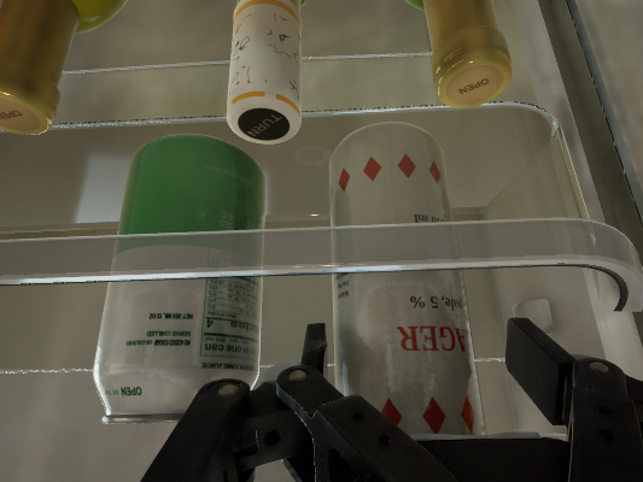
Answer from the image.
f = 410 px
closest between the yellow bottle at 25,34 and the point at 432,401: the point at 432,401
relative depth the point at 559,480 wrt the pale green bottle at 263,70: -0.071 meters
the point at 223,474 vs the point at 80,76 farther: the point at 80,76
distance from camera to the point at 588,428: 0.083 meters
